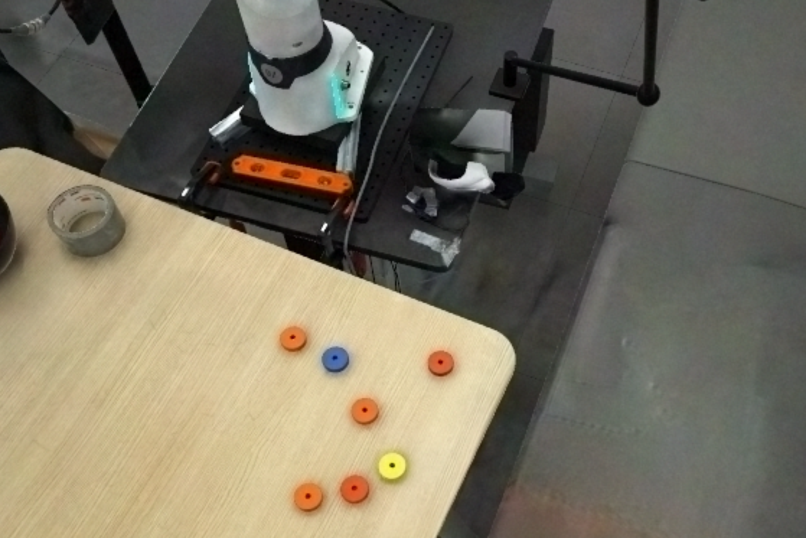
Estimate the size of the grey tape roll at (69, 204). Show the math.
Physical size: about 10.5 cm
Edges: (67, 190), (105, 252)
Apparent size = sqrt((105 - 67)^2 + (252 - 190)^2) = 73 px
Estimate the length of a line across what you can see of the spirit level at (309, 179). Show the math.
Physical size: about 20.2 cm
Edges: (231, 165), (353, 188)
Apparent size = sqrt((353 - 231)^2 + (188 - 165)^2) = 124 px
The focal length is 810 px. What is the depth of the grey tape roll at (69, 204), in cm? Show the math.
Distance = focal length * physical size / apparent size = 810 * 10.5 / 73 = 116.5 cm
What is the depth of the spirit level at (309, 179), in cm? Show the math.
Distance = focal length * physical size / apparent size = 810 * 20.2 / 124 = 132.0 cm
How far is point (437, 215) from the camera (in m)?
1.297
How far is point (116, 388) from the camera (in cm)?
111.7
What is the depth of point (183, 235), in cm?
123.1
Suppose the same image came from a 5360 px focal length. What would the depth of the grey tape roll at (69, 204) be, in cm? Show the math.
Distance = focal length * physical size / apparent size = 5360 * 10.5 / 73 = 771.0 cm
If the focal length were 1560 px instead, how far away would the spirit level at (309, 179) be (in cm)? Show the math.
Distance = focal length * physical size / apparent size = 1560 * 20.2 / 124 = 254.1 cm
